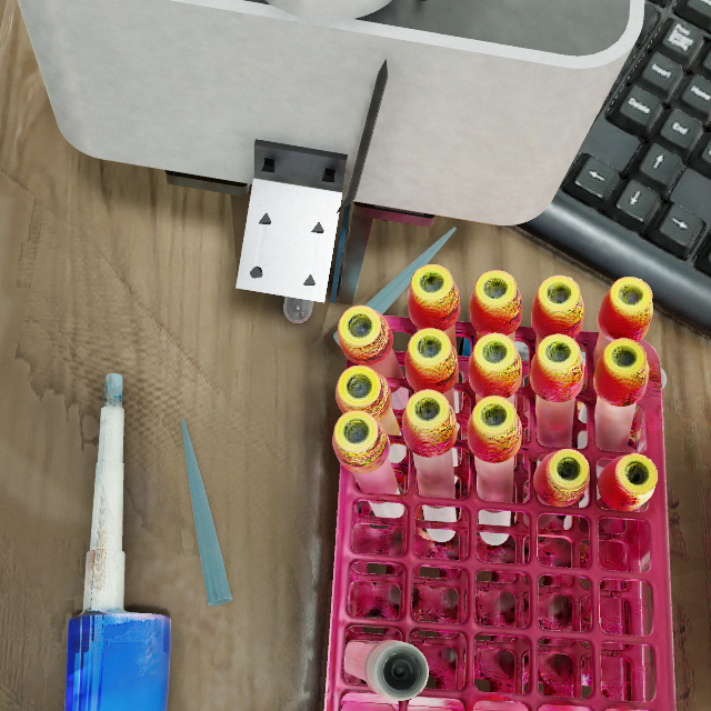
Is pixel column 6, row 77 nearer the camera than the yellow-red capped tube at column 499, row 297 is? no
how far away is the yellow-red capped tube at column 499, row 297 from pixel column 658, row 494
Measure in inches. 3.4 inches
Estimate the real-world distance between pixel column 66, row 629 and pixel column 6, row 77. Measure in inches. 9.3 inches
Between pixel column 261, row 99 and pixel column 66, row 629, which is nearer the lens? pixel column 261, row 99
Checking: how far is pixel column 658, row 494 from my camera right now? Measure in inches. 15.2 inches
In this picture, how far from the camera is pixel column 384, row 547? Measure in inches. 17.3 inches
Estimate how far from the lens pixel column 692, row 689 is. Measure in inches. 17.1 inches
What's the depth to pixel column 659, row 226? Measure in inches. 18.7 inches
